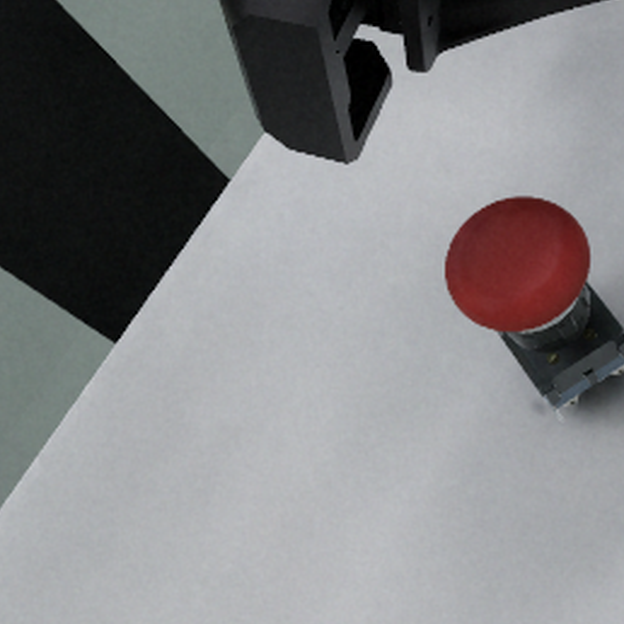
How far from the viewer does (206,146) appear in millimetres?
1501

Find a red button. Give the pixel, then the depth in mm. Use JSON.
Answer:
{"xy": [535, 247], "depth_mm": 306}

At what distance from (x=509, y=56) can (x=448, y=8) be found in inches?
5.71

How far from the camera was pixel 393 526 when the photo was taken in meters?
0.380

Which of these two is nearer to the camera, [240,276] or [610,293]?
[610,293]

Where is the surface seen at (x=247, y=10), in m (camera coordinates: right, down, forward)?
(-0.014, -0.065, 0.247)

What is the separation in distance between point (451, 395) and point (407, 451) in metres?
0.023

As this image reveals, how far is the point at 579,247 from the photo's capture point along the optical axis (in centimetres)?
30.4

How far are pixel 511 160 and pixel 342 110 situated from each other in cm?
15.6

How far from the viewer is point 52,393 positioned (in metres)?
1.448

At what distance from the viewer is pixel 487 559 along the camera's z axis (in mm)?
364

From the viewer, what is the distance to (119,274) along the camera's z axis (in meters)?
0.766

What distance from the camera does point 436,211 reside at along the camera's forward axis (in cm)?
41.8

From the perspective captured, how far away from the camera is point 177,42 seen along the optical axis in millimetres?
1596

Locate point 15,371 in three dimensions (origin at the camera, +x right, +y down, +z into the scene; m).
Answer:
(-0.383, 0.076, 1.485)

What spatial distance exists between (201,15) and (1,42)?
1019 mm
